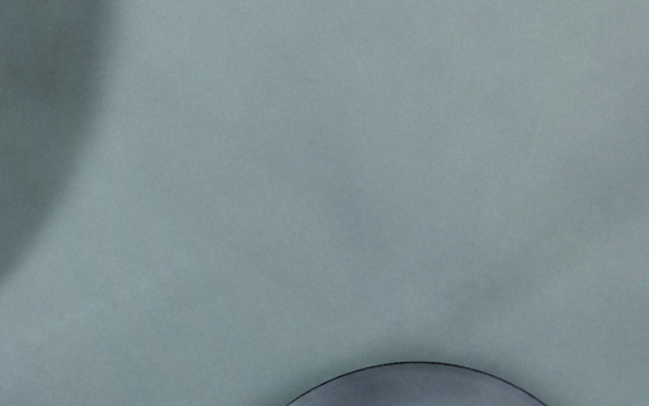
Question: Please report the distance between the lens and the point at (467, 12). Use centimetres. Return JSON.
Answer: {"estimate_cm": 16.7}

Question: Estimate depth: the point at (351, 319). Use centimetres. Return JSON.
Answer: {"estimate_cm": 16.7}

Question: How far is the point at (56, 405) from me, looking through this camera? Use centimetres. Return JSON.
Answer: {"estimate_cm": 16.8}

Question: What's the distance to the point at (92, 179) from the camera position? Use centimetres. Return JSON.
Answer: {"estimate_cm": 16.8}

Question: How far away from the viewer does the point at (88, 280) sit? Use centimetres. Return JSON.
Answer: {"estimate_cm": 16.8}

